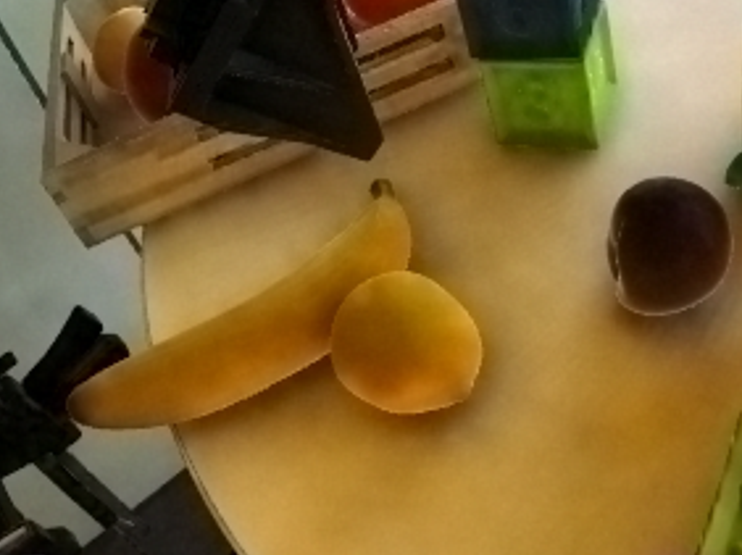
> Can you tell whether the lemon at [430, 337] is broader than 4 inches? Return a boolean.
False
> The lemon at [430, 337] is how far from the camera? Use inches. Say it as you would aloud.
Twelve inches.
